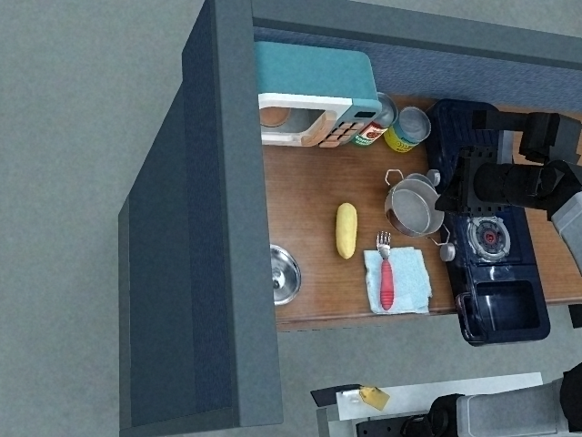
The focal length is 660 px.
Q1. Estimate depth: the yellow corn cob seen at (343, 238). Measure in cm.
A1. Around 104cm.

Q2. The spot at pixel (376, 183) is how far from the grey pot seen at (408, 200) (cm)?
A2. Around 10cm.

Q3. which is deeper the pineapple can seen at (405, 142) or the spot at pixel (414, 430)
A3. The pineapple can seen at (405, 142).

Q4. Which one's further back, the light blue napkin seen at (407, 300) or the spot at pixel (501, 179)?
A4. The light blue napkin seen at (407, 300).

Q5. Say the depth of the spot at pixel (449, 225). Measure in cm.
A5. Around 112cm.

